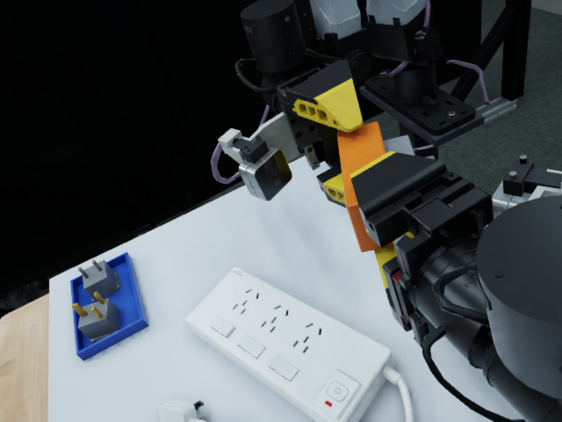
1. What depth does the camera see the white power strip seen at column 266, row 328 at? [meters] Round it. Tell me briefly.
I'd say 0.47 m.
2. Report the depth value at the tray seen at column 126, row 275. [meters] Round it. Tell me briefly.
It's 0.62 m away.
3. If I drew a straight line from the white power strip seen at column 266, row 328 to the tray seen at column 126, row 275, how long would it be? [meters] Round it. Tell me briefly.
Looks like 0.25 m.
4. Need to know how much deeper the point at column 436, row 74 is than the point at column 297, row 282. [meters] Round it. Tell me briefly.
It's 1.27 m deeper.
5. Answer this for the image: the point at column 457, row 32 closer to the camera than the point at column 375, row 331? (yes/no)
No
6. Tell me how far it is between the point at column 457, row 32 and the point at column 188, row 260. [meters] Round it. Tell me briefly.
Approximately 1.55 m.
